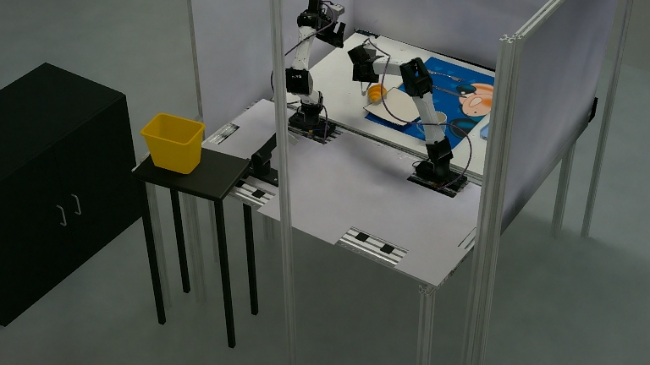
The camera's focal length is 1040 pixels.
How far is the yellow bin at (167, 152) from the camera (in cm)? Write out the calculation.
Actual size ≈ 22.9 cm
Edge pixels: (141, 134), (200, 150)
Size in pixels = √((200 - 141)² + (150 - 134)²) = 61 px
Distance = focal length · actual size / size in pixels = 1040 · 22.9 / 61 = 390.4 cm
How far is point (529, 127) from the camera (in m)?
3.705
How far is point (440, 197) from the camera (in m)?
3.928
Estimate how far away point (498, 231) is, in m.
3.645
